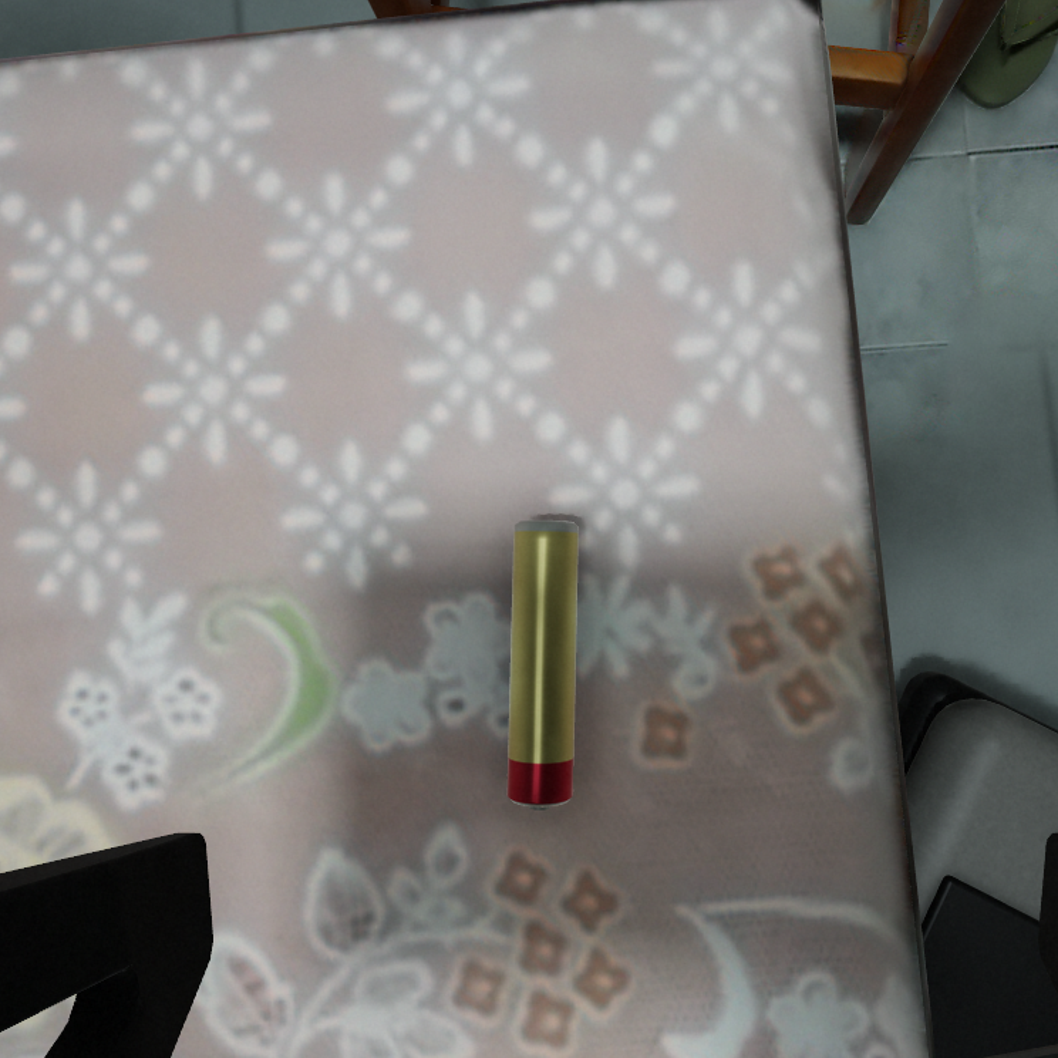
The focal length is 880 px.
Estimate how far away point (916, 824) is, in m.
0.704
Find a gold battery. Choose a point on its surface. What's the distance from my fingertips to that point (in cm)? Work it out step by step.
Where the fingertips would meet: at (625, 889), depth ≈ 9.5 cm
Gold battery: at (531, 686), depth ≈ 13.4 cm
Ahead = object depth - fingertip depth = 13.4 - 9.5 = 3.9 cm
Right of the fingertips ≈ -1.3 cm
Down from the fingertips ≈ -1.4 cm
Total distance = √(ahead² + right² + down²) = √(3.9² + (-1.3)² + (-1.4)²) = 4.3 cm
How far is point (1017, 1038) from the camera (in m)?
0.668
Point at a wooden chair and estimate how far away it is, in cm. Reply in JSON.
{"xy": [902, 90], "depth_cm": 72.3}
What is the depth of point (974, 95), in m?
0.927
